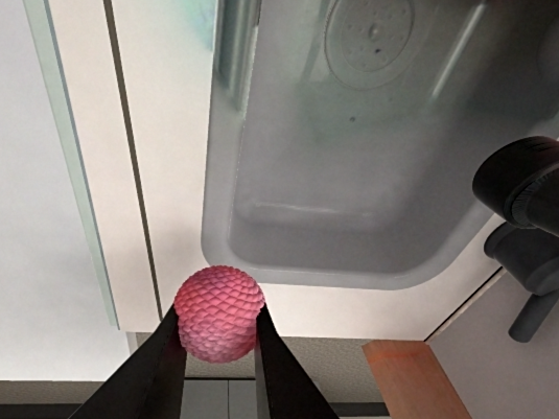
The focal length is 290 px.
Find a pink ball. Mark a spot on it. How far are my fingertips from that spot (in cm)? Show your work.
Where the fingertips would meet: at (224, 299), depth ≈ 13.4 cm
Pink ball: at (206, 313), depth ≈ 10.8 cm
Forward = object depth − fingertip depth = 10.8 − 13.4 = -2.6 cm
Right of the fingertips ≈ -0.5 cm
Down from the fingertips ≈ 0.0 cm
Straight-line distance = √(forward² + right² + down²) = √((-2.6)² + (-0.5)² + 0.0²) = 2.6 cm
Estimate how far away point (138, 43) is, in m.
0.12
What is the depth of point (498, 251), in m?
0.20
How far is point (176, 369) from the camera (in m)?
0.11
